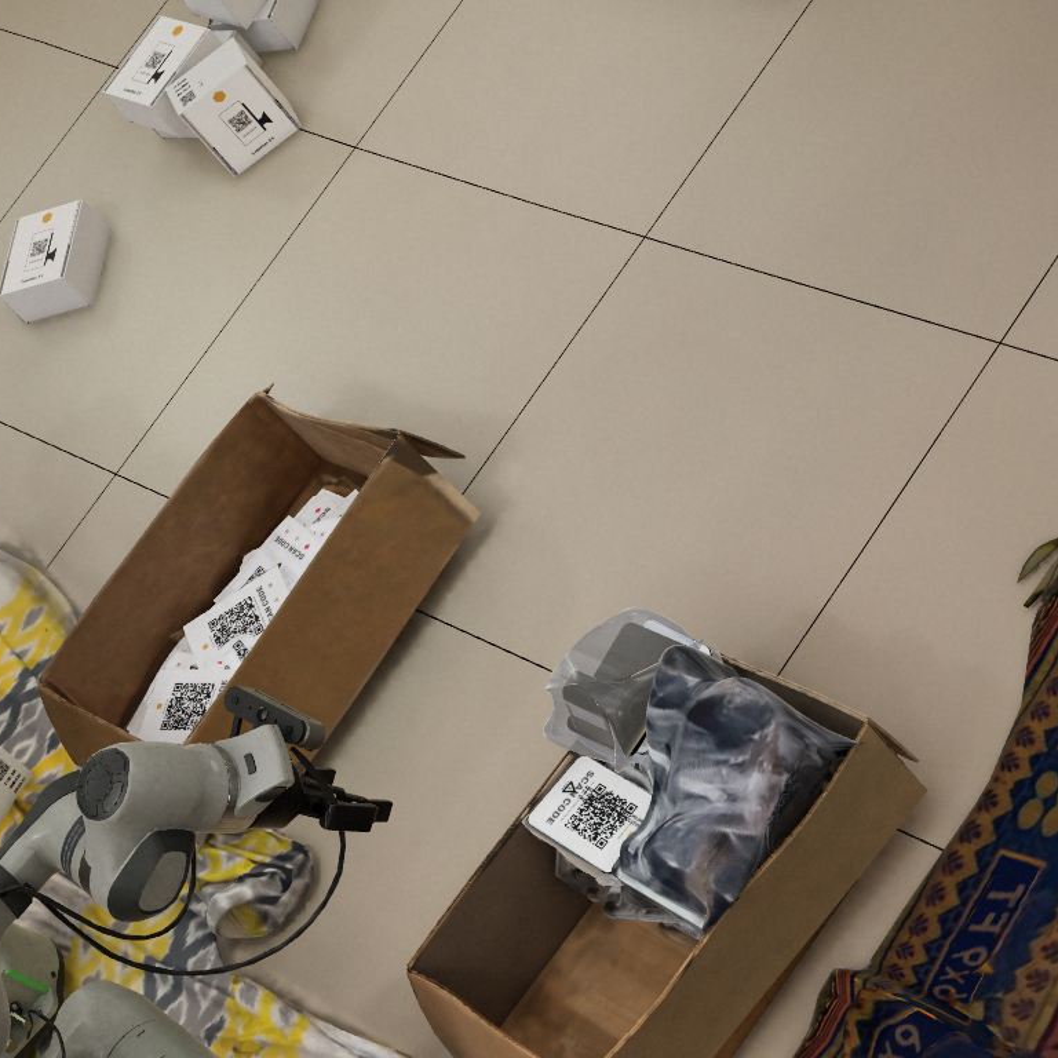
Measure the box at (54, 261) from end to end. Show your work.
Real size: about 17.8 cm
Edges: (40, 319), (69, 202)
Size in the image = sqrt((69 - 40)^2 + (319 - 202)^2) = 121 px
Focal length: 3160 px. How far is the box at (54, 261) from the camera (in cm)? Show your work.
Distance = focal length * real size / size in the image = 3160 * 17.8 / 121 = 464.9 cm
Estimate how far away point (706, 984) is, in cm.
323.9
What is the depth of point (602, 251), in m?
4.117
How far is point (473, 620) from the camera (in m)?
3.879
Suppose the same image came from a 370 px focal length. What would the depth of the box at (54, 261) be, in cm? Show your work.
Distance = focal length * real size / size in the image = 370 * 17.8 / 121 = 54.4 cm
